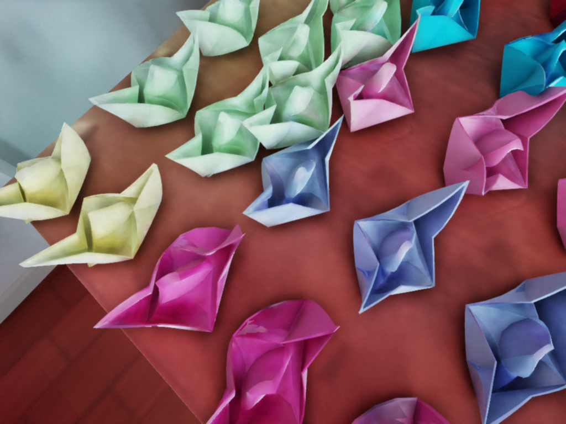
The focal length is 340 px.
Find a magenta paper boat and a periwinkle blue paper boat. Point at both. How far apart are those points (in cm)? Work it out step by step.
Magenta paper boat: pixel (278, 343), depth ~ 14.6 cm
Periwinkle blue paper boat: pixel (382, 253), depth ~ 15.9 cm
Difference in the image plane ~ 6.1 cm
Depth difference = 15.9 - 14.6 = 1.3 cm
Straight-line distance = sqrt(difference in the image plane**2 + depth difference**2) = sqrt(6.1**2 + 1.3**2) = 6.2 cm
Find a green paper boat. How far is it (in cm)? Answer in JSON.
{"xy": [155, 90], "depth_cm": 20.5}
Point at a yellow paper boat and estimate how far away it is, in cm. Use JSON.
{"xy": [110, 222], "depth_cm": 18.0}
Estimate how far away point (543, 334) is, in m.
0.13
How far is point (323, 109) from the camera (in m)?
0.20
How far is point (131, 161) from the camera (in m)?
0.22
